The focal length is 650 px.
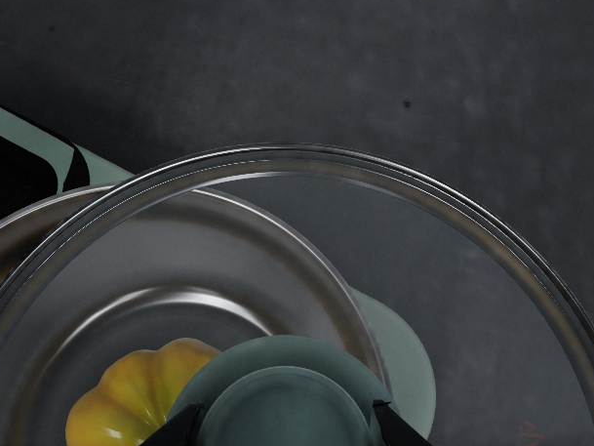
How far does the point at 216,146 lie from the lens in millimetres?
380

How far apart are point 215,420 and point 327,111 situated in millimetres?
304

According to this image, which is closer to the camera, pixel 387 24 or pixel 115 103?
pixel 115 103

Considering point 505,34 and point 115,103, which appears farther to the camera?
point 505,34

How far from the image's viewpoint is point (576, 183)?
37.8 cm

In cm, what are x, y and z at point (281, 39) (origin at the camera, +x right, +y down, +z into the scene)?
(-1.0, -11.4, 40.7)

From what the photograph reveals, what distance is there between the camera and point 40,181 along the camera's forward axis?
1.045 feet

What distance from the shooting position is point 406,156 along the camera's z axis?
1.251ft

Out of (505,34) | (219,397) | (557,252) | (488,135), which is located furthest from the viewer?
(505,34)

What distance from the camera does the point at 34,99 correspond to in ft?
1.272

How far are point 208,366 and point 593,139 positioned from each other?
1.086ft

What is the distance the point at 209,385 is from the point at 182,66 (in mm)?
301

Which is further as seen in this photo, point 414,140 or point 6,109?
point 414,140

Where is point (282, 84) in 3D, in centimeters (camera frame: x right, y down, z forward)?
(-0.9, -8.4, 39.6)

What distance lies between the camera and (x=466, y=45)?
0.409 metres

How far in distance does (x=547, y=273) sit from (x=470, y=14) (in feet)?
0.993

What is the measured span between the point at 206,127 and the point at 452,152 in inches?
5.71

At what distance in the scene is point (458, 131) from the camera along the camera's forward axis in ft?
1.273

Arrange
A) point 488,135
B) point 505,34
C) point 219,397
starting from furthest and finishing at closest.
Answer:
point 505,34, point 488,135, point 219,397

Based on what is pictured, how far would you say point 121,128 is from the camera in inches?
15.06

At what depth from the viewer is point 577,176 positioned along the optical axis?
14.96 inches

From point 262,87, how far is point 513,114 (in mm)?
152

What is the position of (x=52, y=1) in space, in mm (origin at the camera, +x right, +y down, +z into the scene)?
(-155, -140, 412)
